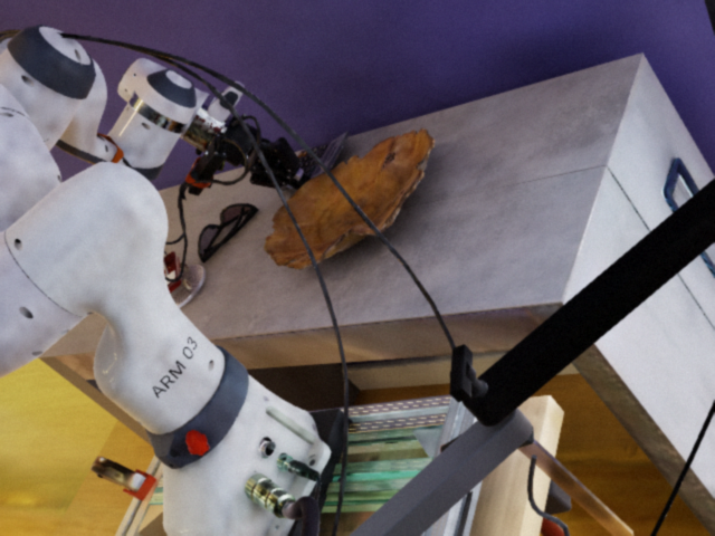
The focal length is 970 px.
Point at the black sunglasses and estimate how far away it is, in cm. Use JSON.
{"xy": [202, 247], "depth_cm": 176.9}
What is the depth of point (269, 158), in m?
1.637
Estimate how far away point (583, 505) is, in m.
0.991
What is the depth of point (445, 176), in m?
1.458
